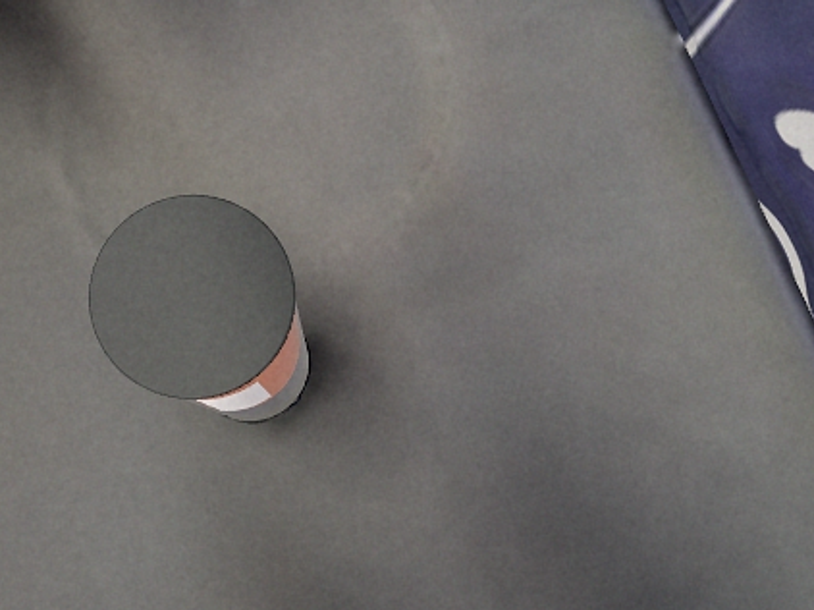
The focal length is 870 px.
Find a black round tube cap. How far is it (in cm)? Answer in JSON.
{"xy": [151, 300], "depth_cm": 17.4}
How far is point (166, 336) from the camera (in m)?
0.17
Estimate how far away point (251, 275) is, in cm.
17.5
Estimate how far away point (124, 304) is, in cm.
17.4
